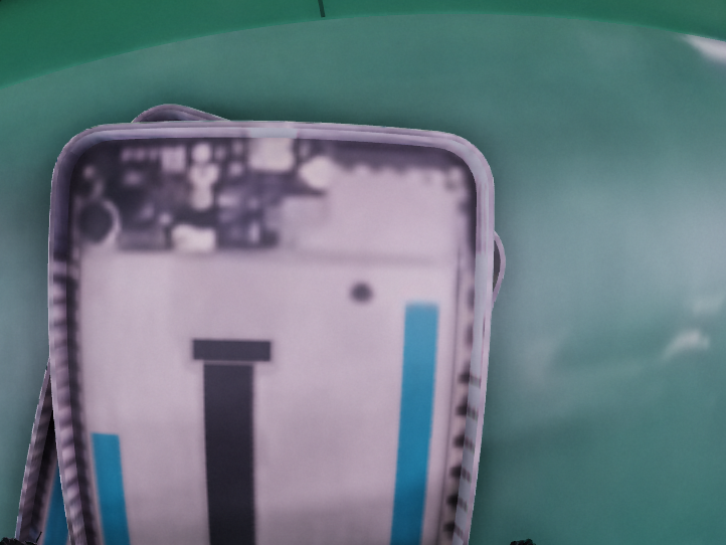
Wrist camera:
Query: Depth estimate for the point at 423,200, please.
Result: It's 8.8 cm away.
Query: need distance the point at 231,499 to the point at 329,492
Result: 1.8 cm
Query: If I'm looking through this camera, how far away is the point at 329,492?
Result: About 8.6 cm.
